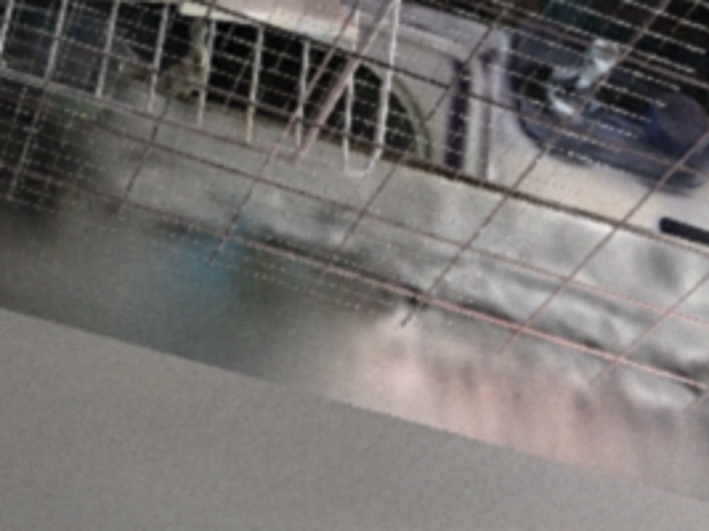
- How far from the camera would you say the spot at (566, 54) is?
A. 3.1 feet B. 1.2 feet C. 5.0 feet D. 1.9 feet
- C
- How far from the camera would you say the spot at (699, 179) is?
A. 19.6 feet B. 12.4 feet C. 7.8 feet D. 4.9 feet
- D
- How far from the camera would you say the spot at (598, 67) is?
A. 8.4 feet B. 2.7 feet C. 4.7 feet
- C
